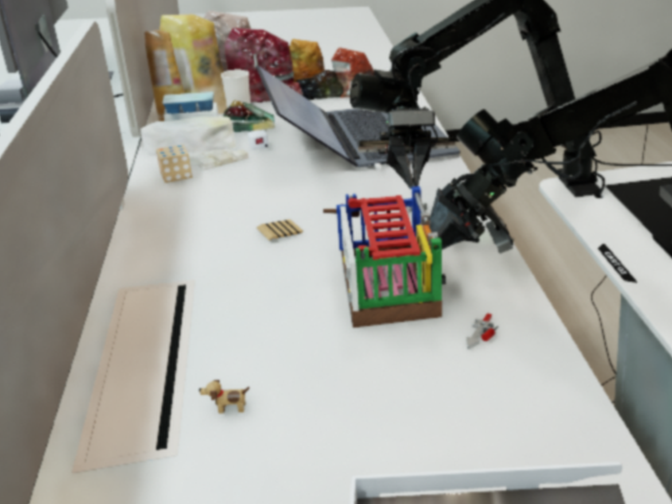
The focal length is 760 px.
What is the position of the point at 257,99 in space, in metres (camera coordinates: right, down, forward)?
(-0.199, -0.405, 2.063)

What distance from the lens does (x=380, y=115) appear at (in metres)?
1.907

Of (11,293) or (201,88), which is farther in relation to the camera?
(201,88)

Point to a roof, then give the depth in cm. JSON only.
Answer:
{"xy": [401, 206], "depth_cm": 124.3}

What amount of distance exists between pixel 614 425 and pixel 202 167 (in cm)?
107.5

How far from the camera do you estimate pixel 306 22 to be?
9.195 feet

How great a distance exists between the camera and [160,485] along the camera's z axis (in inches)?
37.13

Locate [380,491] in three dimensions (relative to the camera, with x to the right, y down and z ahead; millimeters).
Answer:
(35, 175, 572)

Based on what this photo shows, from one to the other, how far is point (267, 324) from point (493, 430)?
40.2 centimetres

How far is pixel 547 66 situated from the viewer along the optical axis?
4.532 ft

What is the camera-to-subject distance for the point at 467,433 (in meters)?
0.961

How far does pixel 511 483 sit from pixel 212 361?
2.115ft

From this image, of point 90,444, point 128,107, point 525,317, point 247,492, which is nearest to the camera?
point 247,492

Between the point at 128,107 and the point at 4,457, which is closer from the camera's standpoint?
the point at 4,457

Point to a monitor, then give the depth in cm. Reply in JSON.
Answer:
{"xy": [35, 2], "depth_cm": 198.2}

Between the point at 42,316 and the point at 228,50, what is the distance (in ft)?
3.789

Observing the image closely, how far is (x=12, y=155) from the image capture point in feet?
3.170

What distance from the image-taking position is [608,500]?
54.6cm

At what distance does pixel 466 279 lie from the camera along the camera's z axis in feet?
4.141
